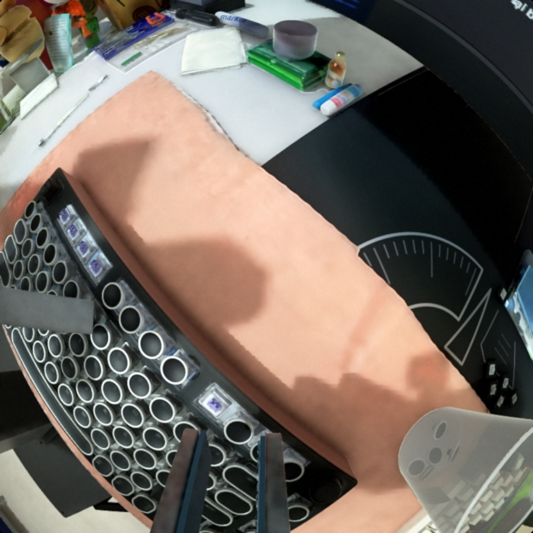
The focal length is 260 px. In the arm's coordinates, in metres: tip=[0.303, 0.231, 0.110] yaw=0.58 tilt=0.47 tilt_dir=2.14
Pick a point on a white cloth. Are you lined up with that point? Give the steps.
White cloth: at (202, 55)
Spot straight below the gripper: (242, 412)
Gap right in the picture ≈ -0.062 m
Gap up in the picture ≈ 0.344 m
Picture right, in the arm's axes = (cos(yaw), sin(yaw)) = (cos(0.58), sin(0.58)) = (0.836, 0.548)
Picture up, in the arm's axes = (-sin(yaw), cos(yaw)) = (-0.548, 0.836)
Move = gap right × picture right + gap up × picture up = -0.062 × (0.836, 0.548) + 0.344 × (-0.548, 0.836) = (-0.240, 0.254) m
Goal = tip + move = (0.303, 0.231) + (-0.240, 0.254) = (0.063, 0.485) m
Distance to move = √((-0.240)² + 0.254²) = 0.349 m
Lined up (within 0.02 m)? 0.349 ≥ 0.02, so no
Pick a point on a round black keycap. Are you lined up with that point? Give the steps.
Round black keycap: at (234, 432)
Spot straight below the gripper: (242, 412)
Gap right in the picture ≈ -0.003 m
Gap up in the picture ≈ -0.009 m
Picture right, in the arm's axes = (cos(yaw), sin(yaw)) = (cos(0.58), sin(0.58)) = (0.836, 0.548)
Picture up, in the arm's axes = (-sin(yaw), cos(yaw)) = (-0.548, 0.836)
Move = gap right × picture right + gap up × picture up = -0.003 × (0.836, 0.548) + (-0.009) × (-0.548, 0.836) = (0.002, -0.009) m
Goal = tip + move = (0.303, 0.231) + (0.002, -0.009) = (0.305, 0.222) m
Distance to move = √(0.002² + (-0.009)²) = 0.009 m
Lined up (within 0.02 m)? 0.009 < 0.02, so yes
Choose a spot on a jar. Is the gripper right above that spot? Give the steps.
Jar: at (298, 44)
Spot straight below the gripper: (242, 412)
Gap right in the picture ≈ 0.044 m
Gap up in the picture ≈ 0.297 m
Picture right, in the arm's axes = (cos(yaw), sin(yaw)) = (cos(0.58), sin(0.58)) = (0.836, 0.548)
Picture up, in the arm's axes = (-sin(yaw), cos(yaw)) = (-0.548, 0.836)
Move = gap right × picture right + gap up × picture up = 0.044 × (0.836, 0.548) + 0.297 × (-0.548, 0.836) = (-0.126, 0.272) m
Goal = tip + move = (0.303, 0.231) + (-0.126, 0.272) = (0.177, 0.503) m
Distance to move = √((-0.126)² + 0.272²) = 0.300 m
Lined up (within 0.02 m)? 0.300 ≥ 0.02, so no
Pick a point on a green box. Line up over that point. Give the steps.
Green box: at (271, 61)
Spot straight below the gripper: (242, 412)
Gap right in the picture ≈ 0.019 m
Gap up in the picture ≈ 0.296 m
Picture right, in the arm's axes = (cos(yaw), sin(yaw)) = (cos(0.58), sin(0.58)) = (0.836, 0.548)
Picture up, in the arm's axes = (-sin(yaw), cos(yaw)) = (-0.548, 0.836)
Move = gap right × picture right + gap up × picture up = 0.019 × (0.836, 0.548) + 0.296 × (-0.548, 0.836) = (-0.146, 0.258) m
Goal = tip + move = (0.303, 0.231) + (-0.146, 0.258) = (0.157, 0.489) m
Distance to move = √((-0.146)² + 0.258²) = 0.296 m
Lined up already (within 0.02 m)? 0.296 ≥ 0.02, so no
